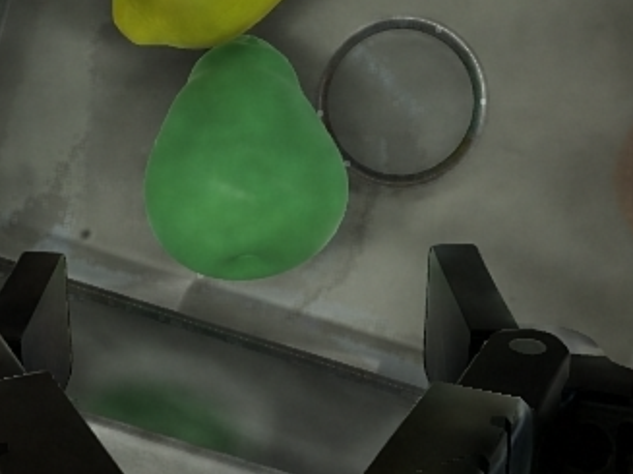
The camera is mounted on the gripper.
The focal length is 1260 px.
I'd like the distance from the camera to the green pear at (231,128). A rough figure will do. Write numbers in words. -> Twenty-eight centimetres.
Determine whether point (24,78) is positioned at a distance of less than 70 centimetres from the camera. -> Yes.
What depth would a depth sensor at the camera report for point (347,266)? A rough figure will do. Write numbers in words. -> Thirty-three centimetres.
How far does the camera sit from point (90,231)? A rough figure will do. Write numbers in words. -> Thirty-two centimetres.
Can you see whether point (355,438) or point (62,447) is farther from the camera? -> Point (355,438).
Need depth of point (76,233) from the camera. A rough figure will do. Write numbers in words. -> Thirty-two centimetres.
